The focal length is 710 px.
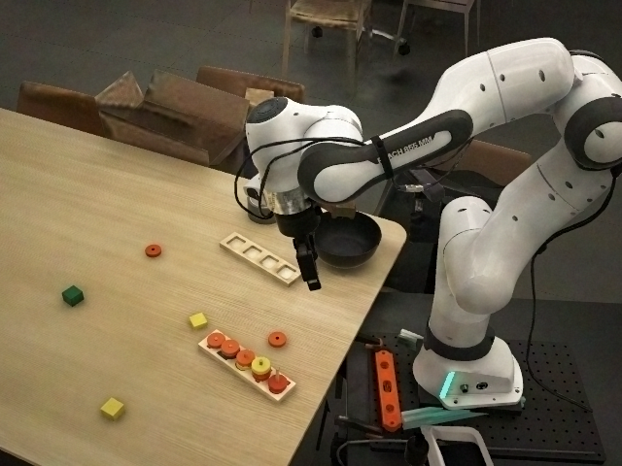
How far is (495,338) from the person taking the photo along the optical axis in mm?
1436

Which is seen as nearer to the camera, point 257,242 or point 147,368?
point 147,368

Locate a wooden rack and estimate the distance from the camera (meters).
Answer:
(248, 250), 1.661 meters

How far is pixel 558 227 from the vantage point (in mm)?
1162

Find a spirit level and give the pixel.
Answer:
[390,406]

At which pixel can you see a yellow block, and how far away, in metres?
[112, 407], 1.300 metres

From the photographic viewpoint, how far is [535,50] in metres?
0.99

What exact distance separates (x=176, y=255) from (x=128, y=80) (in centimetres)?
72.7

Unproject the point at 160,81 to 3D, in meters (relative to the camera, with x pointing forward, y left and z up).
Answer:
(2.117, 0.449, 0.455)

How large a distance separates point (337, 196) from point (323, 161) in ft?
0.19

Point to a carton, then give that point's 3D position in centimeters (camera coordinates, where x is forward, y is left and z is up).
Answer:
(144, 130), at (195.0, 45.9, 28.2)

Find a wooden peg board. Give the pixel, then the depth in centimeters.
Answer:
(265, 388), 134.9 centimeters

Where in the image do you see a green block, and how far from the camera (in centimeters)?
(73, 297), 150.1 centimeters

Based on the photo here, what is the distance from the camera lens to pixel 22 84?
2273 mm

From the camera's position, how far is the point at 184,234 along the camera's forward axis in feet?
5.60

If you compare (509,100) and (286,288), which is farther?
(286,288)

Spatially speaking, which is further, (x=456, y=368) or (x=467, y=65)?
(x=456, y=368)

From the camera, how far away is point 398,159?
1.01 meters

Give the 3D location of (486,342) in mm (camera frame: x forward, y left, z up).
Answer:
(1369, -339, -211)

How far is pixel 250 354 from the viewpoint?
1385 mm

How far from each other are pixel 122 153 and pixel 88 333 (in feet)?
2.18

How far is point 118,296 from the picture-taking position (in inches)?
60.68

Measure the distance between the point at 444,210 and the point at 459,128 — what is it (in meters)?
0.35
